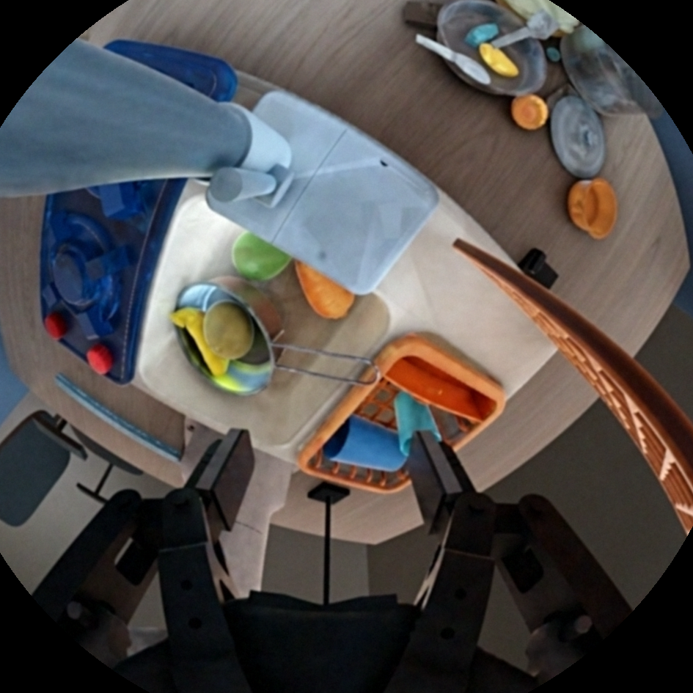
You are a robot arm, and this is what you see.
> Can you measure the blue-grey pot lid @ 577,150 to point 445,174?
165 mm.
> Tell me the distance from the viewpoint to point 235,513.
80 mm.
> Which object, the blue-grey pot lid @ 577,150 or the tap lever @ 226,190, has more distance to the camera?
The blue-grey pot lid.
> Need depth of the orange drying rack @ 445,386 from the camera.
209 mm.
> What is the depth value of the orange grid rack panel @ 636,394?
34 mm.
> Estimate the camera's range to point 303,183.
102 mm.
